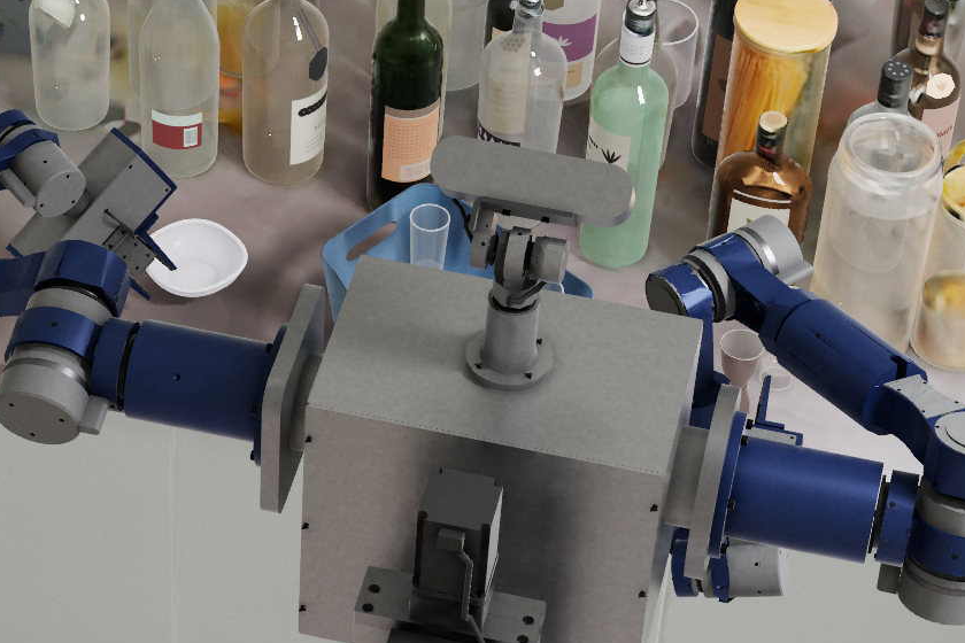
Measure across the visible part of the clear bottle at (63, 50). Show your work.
Physical size ≈ 8.1 cm
Edge pixels: (31, 50), (110, 50)
Size in pixels = 110 − 31 = 79 px
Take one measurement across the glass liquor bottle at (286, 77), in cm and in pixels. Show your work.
Physical size ≈ 8.6 cm
Edge pixels: (242, 77), (327, 77)
Size in pixels = 327 − 242 = 85 px
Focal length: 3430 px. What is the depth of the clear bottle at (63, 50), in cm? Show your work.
Depth = focal length × physical size ÷ size in pixels = 3430 × 8.1 ÷ 79 = 351.7 cm
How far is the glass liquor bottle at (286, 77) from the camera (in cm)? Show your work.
Depth = focal length × physical size ÷ size in pixels = 3430 × 8.6 ÷ 85 = 347.0 cm
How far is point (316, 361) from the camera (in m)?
2.73
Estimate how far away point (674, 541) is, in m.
3.00
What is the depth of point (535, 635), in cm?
258.3
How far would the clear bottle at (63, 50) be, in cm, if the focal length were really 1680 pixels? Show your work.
Depth = focal length × physical size ÷ size in pixels = 1680 × 8.1 ÷ 79 = 172.3 cm
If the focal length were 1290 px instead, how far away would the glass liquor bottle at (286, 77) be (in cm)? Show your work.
Depth = focal length × physical size ÷ size in pixels = 1290 × 8.6 ÷ 85 = 130.5 cm
